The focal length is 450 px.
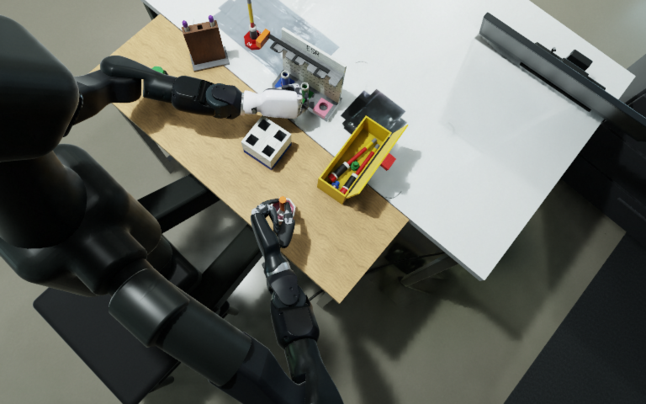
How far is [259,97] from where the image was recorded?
1074mm

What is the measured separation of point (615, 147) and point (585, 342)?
795 millimetres

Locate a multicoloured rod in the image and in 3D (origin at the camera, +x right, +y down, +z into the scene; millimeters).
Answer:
[340,169], at (44, -84, 1161)

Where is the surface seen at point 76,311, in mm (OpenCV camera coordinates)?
(-726, 324, 1327)

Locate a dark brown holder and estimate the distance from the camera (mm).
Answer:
[211, 50], 1197 mm

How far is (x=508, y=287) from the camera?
1884 mm

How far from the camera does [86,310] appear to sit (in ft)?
4.364

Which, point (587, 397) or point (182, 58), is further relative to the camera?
point (587, 397)

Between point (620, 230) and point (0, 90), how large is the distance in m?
2.260

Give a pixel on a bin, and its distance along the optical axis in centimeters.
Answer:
(369, 128), 119.4 centimeters

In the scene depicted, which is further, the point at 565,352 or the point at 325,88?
the point at 565,352

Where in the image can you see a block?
(256,144)

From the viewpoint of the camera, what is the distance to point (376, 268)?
6.127ft

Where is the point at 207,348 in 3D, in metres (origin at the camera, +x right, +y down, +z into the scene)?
(-0.178, 0.225, 0.693)

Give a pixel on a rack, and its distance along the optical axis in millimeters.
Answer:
[323,91], 1207 millimeters

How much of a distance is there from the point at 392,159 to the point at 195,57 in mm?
603

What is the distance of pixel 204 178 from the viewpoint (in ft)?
3.802

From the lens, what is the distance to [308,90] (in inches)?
46.95

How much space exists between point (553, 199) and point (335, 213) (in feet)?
4.302

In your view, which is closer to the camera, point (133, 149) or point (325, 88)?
point (325, 88)

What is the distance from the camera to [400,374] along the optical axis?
69.37 inches

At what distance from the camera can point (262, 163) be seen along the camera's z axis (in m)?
1.175
